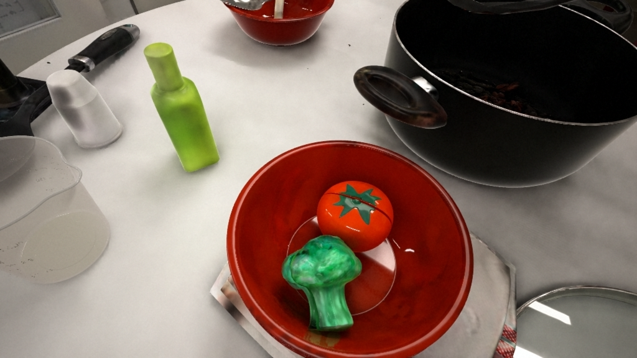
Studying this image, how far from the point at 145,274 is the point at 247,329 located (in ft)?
0.320

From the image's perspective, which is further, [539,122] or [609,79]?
[609,79]

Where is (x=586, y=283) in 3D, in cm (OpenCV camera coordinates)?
(23.0, 9.0, 27.1)

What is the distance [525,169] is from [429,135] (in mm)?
86

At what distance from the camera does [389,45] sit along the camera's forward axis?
32.7 centimetres

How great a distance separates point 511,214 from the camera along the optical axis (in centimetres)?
31.0

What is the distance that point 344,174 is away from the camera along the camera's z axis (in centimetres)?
27.3

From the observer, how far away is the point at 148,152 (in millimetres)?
330

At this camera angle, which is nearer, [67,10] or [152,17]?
[152,17]

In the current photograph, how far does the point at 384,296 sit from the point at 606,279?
0.671 feet

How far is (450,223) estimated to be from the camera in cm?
22.5

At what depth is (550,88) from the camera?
404 millimetres

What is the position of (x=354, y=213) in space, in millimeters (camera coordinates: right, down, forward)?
(26, 25, 227)

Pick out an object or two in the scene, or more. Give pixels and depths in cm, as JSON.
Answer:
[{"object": "green broccoli toy", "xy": [315, 325], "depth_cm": 19.7}, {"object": "small container", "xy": [79, 94], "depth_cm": 28.9}, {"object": "red tomato toy", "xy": [347, 218], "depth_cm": 22.6}, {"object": "black serving spoon", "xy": [127, 34], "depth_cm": 43.4}, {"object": "green bottle", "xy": [194, 150], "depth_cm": 29.9}]

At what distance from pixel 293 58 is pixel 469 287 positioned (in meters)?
0.378

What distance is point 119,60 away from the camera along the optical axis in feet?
1.394

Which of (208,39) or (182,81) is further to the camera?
(208,39)

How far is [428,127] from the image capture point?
0.757 feet
